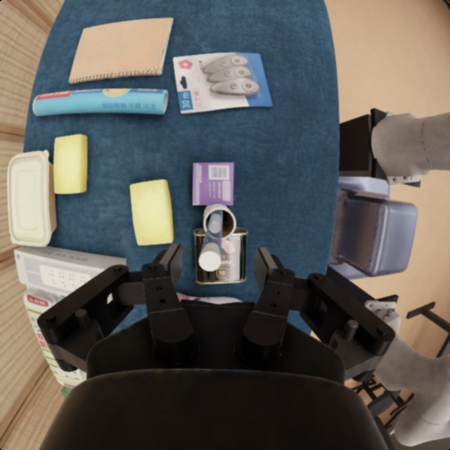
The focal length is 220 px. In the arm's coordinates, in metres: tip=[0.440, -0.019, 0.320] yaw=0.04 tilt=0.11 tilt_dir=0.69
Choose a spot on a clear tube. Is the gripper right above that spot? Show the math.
Clear tube: pixel (216, 225)
Going straight down, the gripper lands at: (207, 211)
Gap right in the image ≈ 0.007 m
Gap up in the image ≈ 0.000 m
Image right, in the arm's axes = (cos(yaw), sin(yaw)) = (cos(0.04), sin(0.04)) = (0.999, 0.040)
Image up, in the arm's axes = (-sin(yaw), cos(yaw)) = (-0.040, 0.999)
Move = gap right × image right + gap up × image up = 0.007 × (0.999, 0.040) + 0.000 × (-0.040, 0.999) = (0.007, 0.000) m
Goal = tip + move = (0.440, -0.019) + (0.007, 0.000) = (0.447, -0.019) m
Length of the move = √(0.007² + 0.000²) = 0.007 m
Lined up (within 0.02 m)? 0.007 < 0.02, so yes
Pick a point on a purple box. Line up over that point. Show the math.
Purple box: pixel (208, 184)
Going straight down, the gripper lands at: (207, 211)
Gap right in the image ≈ -0.003 m
Gap up in the image ≈ 0.050 m
Image right, in the arm's axes = (cos(yaw), sin(yaw)) = (cos(0.04), sin(0.04)) = (0.999, 0.040)
Image up, in the arm's axes = (-sin(yaw), cos(yaw)) = (-0.040, 0.999)
Move = gap right × image right + gap up × image up = -0.003 × (0.999, 0.040) + 0.050 × (-0.040, 0.999) = (-0.005, 0.050) m
Goal = tip + move = (0.440, -0.019) + (-0.005, 0.050) = (0.435, 0.031) m
Length of the move = √((-0.005)² + 0.050²) = 0.050 m
Lined up before the move (within 0.02 m)? 0.050 ≥ 0.02, so no
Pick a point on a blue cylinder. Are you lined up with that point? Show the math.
Blue cylinder: pixel (154, 100)
Going straight down, the gripper lands at: (207, 211)
Gap right in the image ≈ -0.101 m
Gap up in the image ≈ 0.191 m
Image right, in the arm's axes = (cos(yaw), sin(yaw)) = (cos(0.04), sin(0.04)) = (0.999, 0.040)
Image up, in the arm's axes = (-sin(yaw), cos(yaw)) = (-0.040, 0.999)
Move = gap right × image right + gap up × image up = -0.101 × (0.999, 0.040) + 0.191 × (-0.040, 0.999) = (-0.109, 0.187) m
Goal = tip + move = (0.440, -0.019) + (-0.109, 0.187) = (0.331, 0.168) m
Length of the move = √((-0.109)² + 0.187²) = 0.216 m
Lined up (within 0.02 m)? 0.216 ≥ 0.02, so no
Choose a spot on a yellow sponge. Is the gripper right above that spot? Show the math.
Yellow sponge: pixel (66, 162)
Going straight down, the gripper lands at: (207, 211)
Gap right in the image ≈ -0.270 m
Gap up in the image ≈ 0.091 m
Image right, in the arm's axes = (cos(yaw), sin(yaw)) = (cos(0.04), sin(0.04)) = (0.999, 0.040)
Image up, in the arm's axes = (-sin(yaw), cos(yaw)) = (-0.040, 0.999)
Move = gap right × image right + gap up × image up = -0.270 × (0.999, 0.040) + 0.091 × (-0.040, 0.999) = (-0.273, 0.080) m
Goal = tip + move = (0.440, -0.019) + (-0.273, 0.080) = (0.167, 0.061) m
Length of the move = √((-0.273)² + 0.080²) = 0.284 m
Lined up (within 0.02 m)? 0.284 ≥ 0.02, so no
